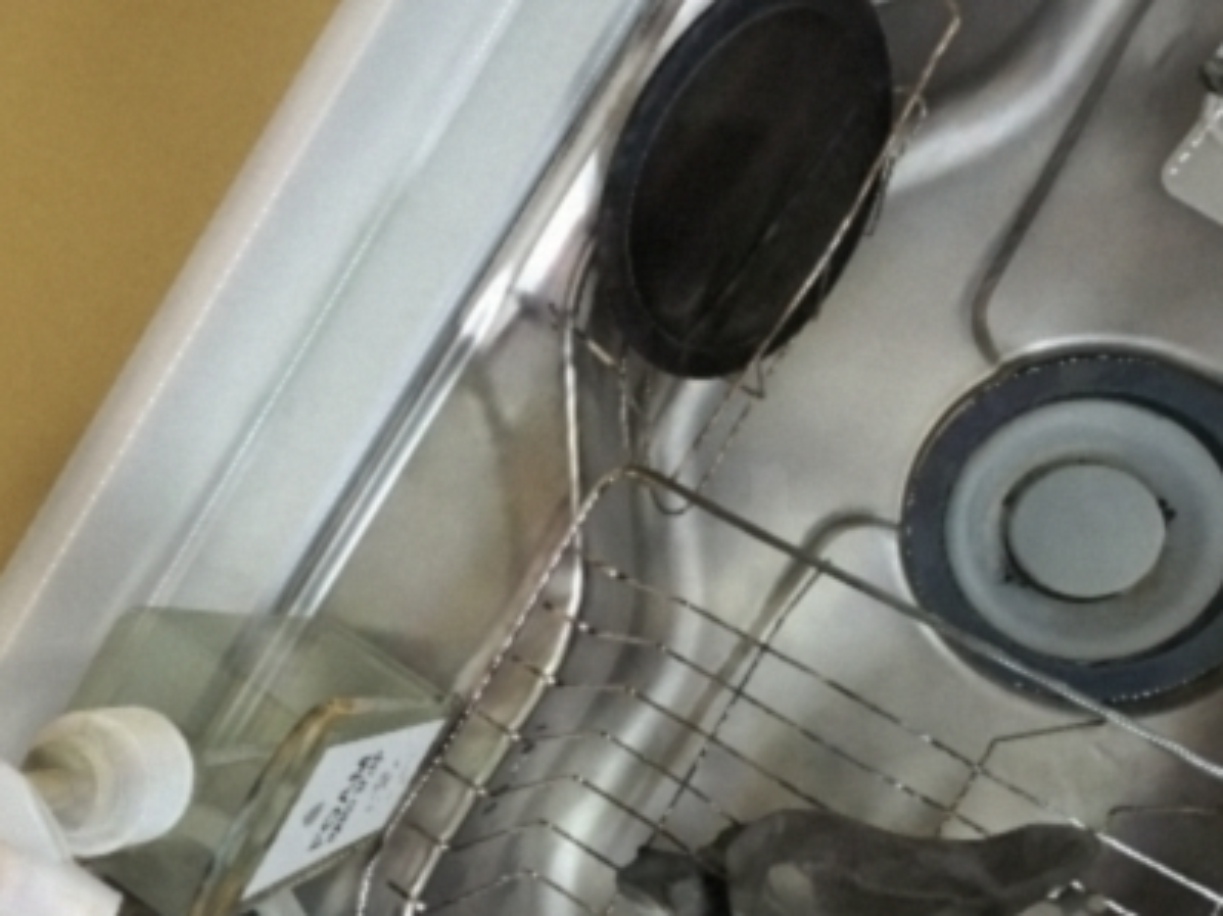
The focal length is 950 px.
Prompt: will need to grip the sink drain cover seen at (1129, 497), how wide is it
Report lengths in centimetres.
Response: 14.6

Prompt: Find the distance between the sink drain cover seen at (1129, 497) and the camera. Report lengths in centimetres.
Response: 51.6

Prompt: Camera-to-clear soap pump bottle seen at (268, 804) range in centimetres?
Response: 23.9

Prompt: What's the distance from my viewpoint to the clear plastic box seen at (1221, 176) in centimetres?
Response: 45.6

